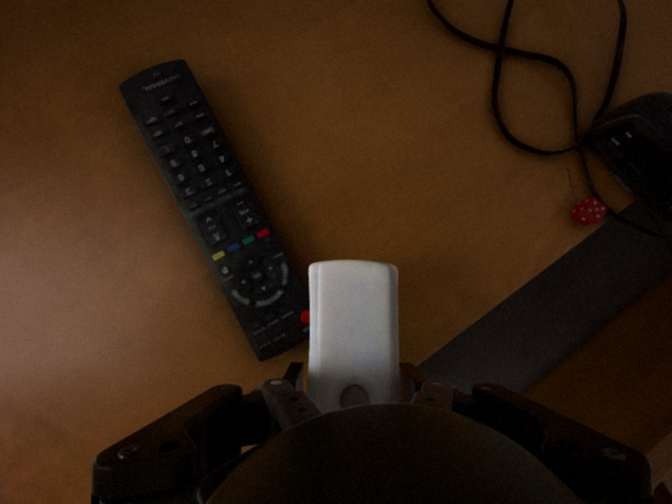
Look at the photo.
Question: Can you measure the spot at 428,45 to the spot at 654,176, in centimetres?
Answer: around 20.4 centimetres

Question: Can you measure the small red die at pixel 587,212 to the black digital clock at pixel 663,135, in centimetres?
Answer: around 6.8 centimetres

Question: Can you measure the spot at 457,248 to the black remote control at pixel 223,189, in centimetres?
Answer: around 17.7 centimetres

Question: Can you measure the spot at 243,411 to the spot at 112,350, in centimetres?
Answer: around 15.3 centimetres

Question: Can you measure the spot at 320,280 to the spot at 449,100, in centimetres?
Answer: around 19.8 centimetres

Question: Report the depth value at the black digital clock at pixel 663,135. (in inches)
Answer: around 9.1 inches

